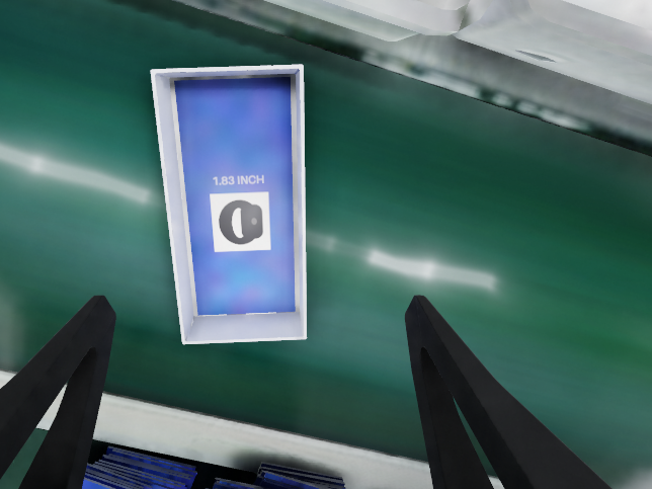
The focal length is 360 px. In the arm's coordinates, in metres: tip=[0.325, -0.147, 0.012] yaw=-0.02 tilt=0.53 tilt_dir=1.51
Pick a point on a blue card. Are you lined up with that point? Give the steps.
Blue card: at (237, 196)
Spot straight below the gripper: (263, 221)
Offset right in the picture ≈ -0.013 m
Offset up in the picture ≈ 0.015 m
Picture right, in the arm's axes = (cos(yaw), sin(yaw)) = (cos(-0.02), sin(-0.02)) = (1.000, -0.020)
Picture up, in the arm's axes = (-sin(yaw), cos(yaw)) = (0.020, 1.000)
Move = offset right · picture right + offset up · picture up = -0.013 · (1.000, -0.020) + 0.015 · (0.020, 1.000) = (-0.013, 0.015) m
New position = tip + move = (0.325, -0.147) + (-0.013, 0.015) = (0.312, -0.132) m
Length of the move = √((-0.013)² + 0.015²) = 0.01985 m
Lined up (within 0.02 m)? 0.01985 < 0.02, so yes
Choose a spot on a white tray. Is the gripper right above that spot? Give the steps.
White tray: at (293, 331)
Spot straight below the gripper: (263, 221)
Offset right in the picture ≈ 0.017 m
Offset up in the picture ≈ -0.061 m
Picture right, in the arm's axes = (cos(yaw), sin(yaw)) = (cos(-0.02), sin(-0.02)) = (1.000, -0.020)
Picture up, in the arm's axes = (-sin(yaw), cos(yaw)) = (0.020, 1.000)
Move = offset right · picture right + offset up · picture up = 0.017 · (1.000, -0.020) + (-0.061) · (0.020, 1.000) = (0.016, -0.061) m
New position = tip + move = (0.325, -0.147) + (0.016, -0.061) = (0.341, -0.208) m
Length of the move = √(0.016² + (-0.061)²) = 0.063 m
Lined up (within 0.02 m)? 0.063 ≥ 0.02, so no
